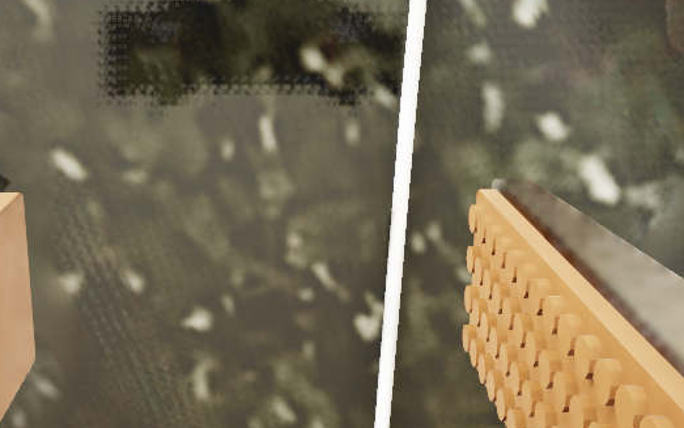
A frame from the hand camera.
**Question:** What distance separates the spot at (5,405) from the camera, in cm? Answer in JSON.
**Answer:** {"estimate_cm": 9.1}

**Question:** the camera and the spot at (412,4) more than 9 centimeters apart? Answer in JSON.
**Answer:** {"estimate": true}

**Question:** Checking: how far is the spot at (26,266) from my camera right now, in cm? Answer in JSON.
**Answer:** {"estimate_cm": 9.9}

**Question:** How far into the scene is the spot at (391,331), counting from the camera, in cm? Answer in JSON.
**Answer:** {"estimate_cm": 20.5}

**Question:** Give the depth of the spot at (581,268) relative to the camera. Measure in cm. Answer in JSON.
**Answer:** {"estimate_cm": 7.4}

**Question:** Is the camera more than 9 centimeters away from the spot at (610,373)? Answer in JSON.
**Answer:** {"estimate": false}

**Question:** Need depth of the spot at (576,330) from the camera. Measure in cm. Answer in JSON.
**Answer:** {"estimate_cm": 6.8}

